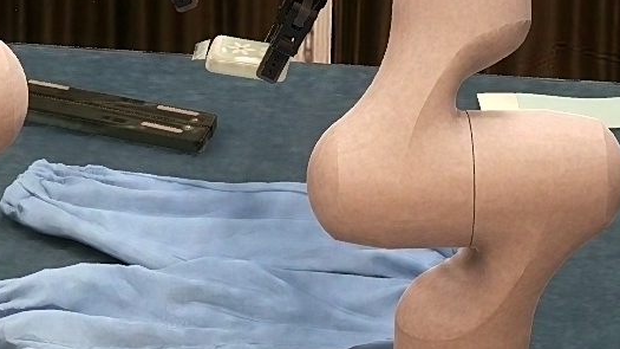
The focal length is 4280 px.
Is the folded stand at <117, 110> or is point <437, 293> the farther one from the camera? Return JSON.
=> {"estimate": "folded stand at <117, 110>"}
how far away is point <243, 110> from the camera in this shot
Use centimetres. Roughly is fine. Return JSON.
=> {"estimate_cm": 433}
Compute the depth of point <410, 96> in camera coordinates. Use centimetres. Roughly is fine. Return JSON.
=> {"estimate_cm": 340}
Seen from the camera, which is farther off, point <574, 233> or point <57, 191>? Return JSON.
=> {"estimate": "point <57, 191>"}
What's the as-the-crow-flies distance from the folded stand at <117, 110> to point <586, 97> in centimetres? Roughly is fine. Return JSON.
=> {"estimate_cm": 48}
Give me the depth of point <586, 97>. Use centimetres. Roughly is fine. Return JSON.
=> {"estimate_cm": 437}
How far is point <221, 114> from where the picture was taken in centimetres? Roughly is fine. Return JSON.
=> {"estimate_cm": 432}
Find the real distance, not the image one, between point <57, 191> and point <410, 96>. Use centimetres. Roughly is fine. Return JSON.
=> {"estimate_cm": 77}
